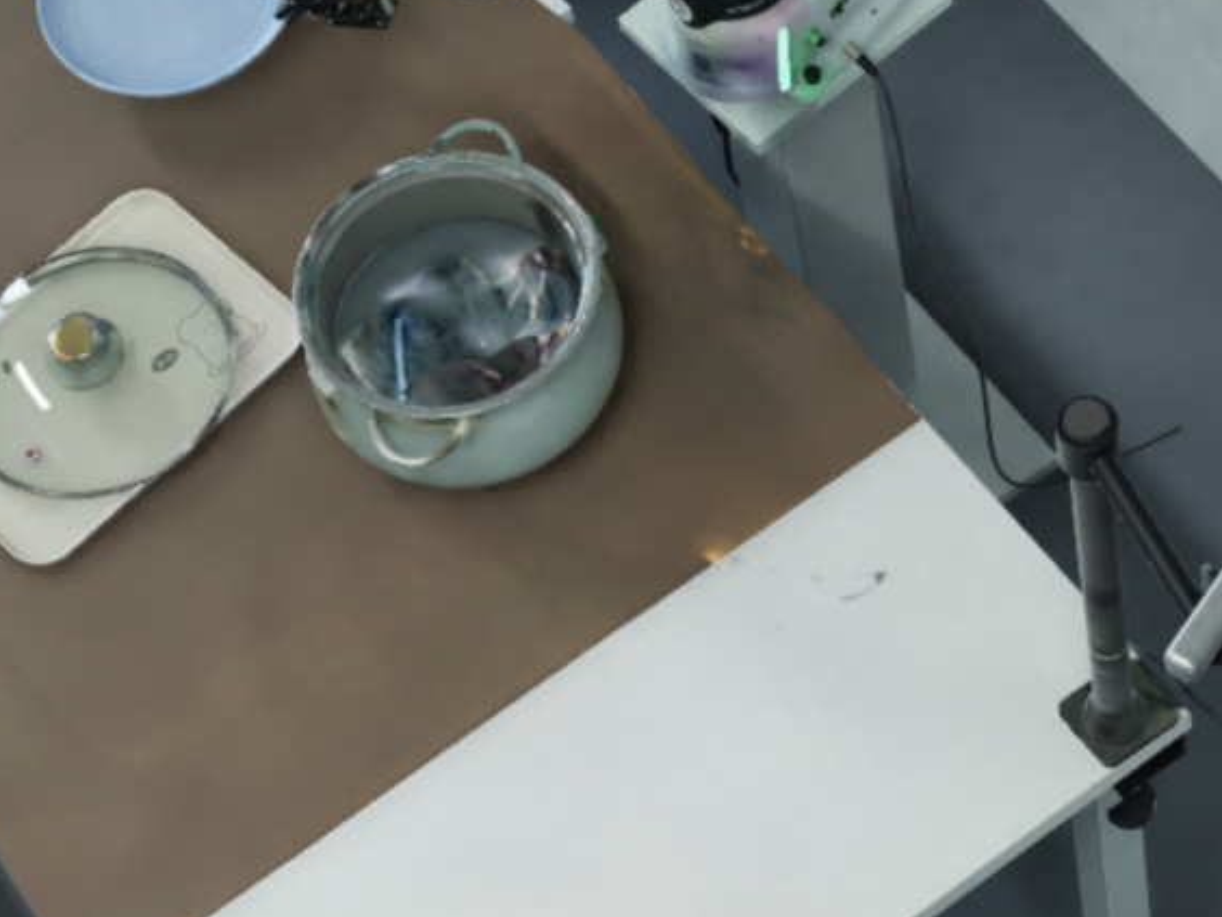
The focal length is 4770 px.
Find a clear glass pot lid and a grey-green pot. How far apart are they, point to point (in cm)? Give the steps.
Clear glass pot lid: at (126, 380), depth ~ 378.5 cm
Grey-green pot: at (373, 430), depth ~ 362.6 cm
Offset in the image plane ~ 20.0 cm
Depth offset = 378.5 - 362.6 = 15.9 cm
Distance = sqrt(offset in the image plane**2 + depth offset**2) = sqrt(20.0**2 + 15.9**2) = 25.6 cm
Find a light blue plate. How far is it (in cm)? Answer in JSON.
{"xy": [206, 14], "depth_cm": 393.0}
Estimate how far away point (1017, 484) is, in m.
4.455
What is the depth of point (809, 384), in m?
3.731
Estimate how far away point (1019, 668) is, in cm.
358.6
